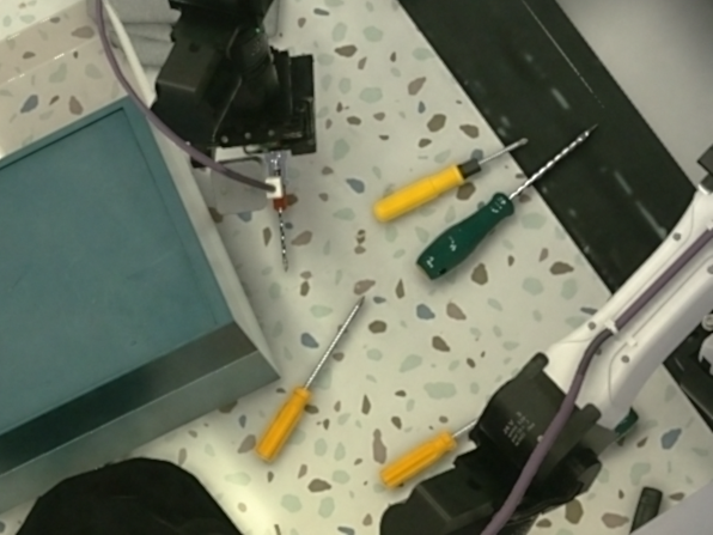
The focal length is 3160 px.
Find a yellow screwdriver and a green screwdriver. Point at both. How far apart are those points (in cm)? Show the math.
Yellow screwdriver: pixel (402, 464), depth ≈ 263.0 cm
Green screwdriver: pixel (442, 265), depth ≈ 267.9 cm
Gap across the image ≈ 16.8 cm
Depth gap = 267.9 − 263.0 = 4.9 cm
Distance = √(gap across the image² + depth gap²) = √(16.8² + 4.9²) = 17.5 cm
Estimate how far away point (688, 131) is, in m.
2.684
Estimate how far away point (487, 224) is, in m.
2.687
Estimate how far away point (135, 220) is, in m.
2.629
